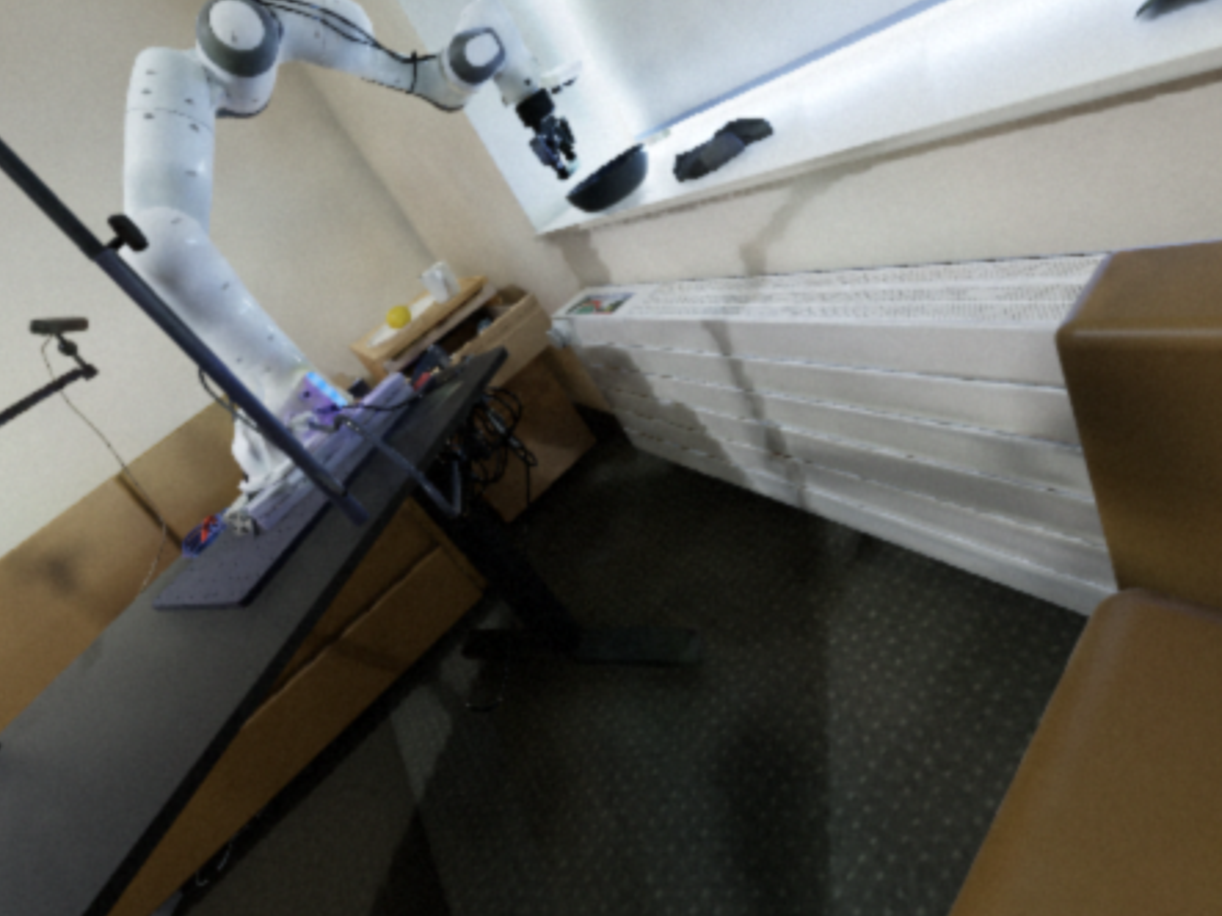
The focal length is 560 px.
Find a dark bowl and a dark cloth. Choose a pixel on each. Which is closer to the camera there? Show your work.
Dark bowl: pixel (594, 188), depth ~ 106.9 cm
Dark cloth: pixel (737, 136), depth ~ 90.3 cm
Depths: 90.3 < 106.9
Closer to the camera: dark cloth
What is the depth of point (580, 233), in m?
1.252
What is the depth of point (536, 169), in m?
1.388
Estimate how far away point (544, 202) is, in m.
1.409
